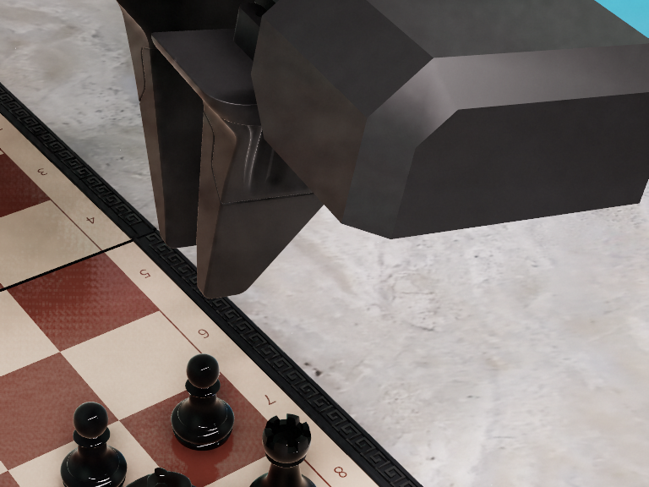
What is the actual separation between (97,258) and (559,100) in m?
0.224

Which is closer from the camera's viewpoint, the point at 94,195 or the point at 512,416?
the point at 512,416

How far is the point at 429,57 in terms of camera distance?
20.3 cm

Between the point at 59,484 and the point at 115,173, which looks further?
the point at 115,173

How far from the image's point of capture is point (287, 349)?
41.1cm

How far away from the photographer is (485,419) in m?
0.392

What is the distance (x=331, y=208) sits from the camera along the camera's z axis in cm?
21.4

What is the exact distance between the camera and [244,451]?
35.4cm

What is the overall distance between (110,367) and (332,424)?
2.44 inches

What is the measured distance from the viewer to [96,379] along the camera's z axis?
371 millimetres

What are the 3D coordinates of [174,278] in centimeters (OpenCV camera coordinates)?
(-4.3, 1.0, 40.4)

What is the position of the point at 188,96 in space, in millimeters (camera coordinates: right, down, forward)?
(-30, -32, 311)

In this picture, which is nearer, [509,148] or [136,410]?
[509,148]

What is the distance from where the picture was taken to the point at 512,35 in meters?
0.216

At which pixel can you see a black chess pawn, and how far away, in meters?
(202, 407), 0.349 meters

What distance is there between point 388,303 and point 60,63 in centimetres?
17.9

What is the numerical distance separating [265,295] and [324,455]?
0.086 meters

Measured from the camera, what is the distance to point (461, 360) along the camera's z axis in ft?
1.349
